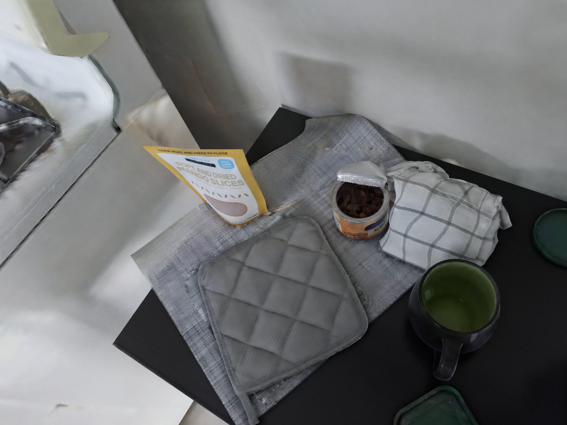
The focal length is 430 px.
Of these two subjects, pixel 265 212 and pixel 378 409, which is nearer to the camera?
pixel 378 409

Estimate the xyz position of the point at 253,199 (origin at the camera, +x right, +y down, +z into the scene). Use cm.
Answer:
(-4.5, -2.0, 66.1)

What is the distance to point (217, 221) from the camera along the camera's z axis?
72.4 centimetres

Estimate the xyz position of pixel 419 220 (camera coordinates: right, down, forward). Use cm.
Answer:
(19.0, 1.1, 59.9)

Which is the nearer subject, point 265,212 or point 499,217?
point 499,217

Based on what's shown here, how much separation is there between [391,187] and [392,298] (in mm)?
162

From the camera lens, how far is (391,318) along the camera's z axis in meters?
0.595

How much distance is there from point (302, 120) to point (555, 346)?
524mm

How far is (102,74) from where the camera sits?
0.609 metres

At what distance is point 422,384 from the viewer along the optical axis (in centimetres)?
54.9

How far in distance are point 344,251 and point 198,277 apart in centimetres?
22.7

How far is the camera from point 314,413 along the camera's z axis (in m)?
0.558

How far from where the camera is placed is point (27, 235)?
0.612m

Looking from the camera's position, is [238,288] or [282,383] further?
[238,288]

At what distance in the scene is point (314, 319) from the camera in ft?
1.977

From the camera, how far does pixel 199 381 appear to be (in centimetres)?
60.6

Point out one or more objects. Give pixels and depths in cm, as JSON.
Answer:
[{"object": "can", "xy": [357, 172], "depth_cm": 63.0}, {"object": "grey quilted pot holder", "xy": [292, 285], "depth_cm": 63.3}, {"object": "dark green mug", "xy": [467, 309], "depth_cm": 57.5}]

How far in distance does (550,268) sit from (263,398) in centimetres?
42.8
